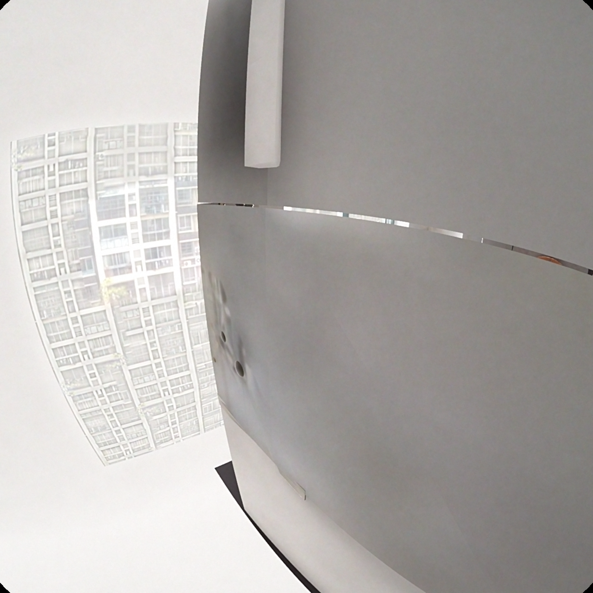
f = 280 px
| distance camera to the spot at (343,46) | 24 cm |
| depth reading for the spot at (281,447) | 60 cm |
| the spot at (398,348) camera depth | 30 cm |
